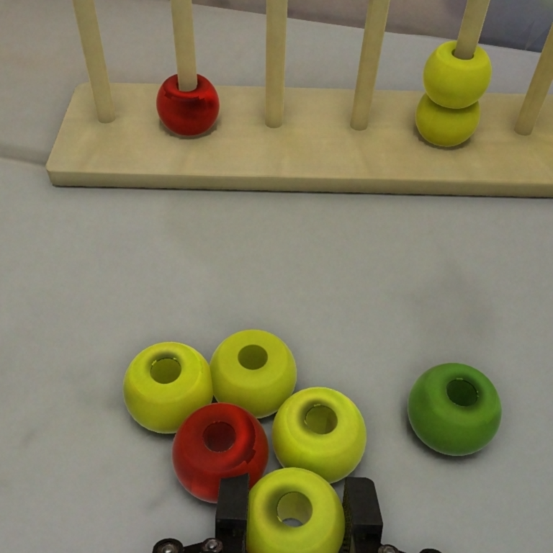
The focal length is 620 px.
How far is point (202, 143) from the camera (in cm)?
27.9
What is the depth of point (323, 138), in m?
0.284
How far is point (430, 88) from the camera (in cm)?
26.3
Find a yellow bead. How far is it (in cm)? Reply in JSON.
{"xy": [471, 83], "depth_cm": 25.4}
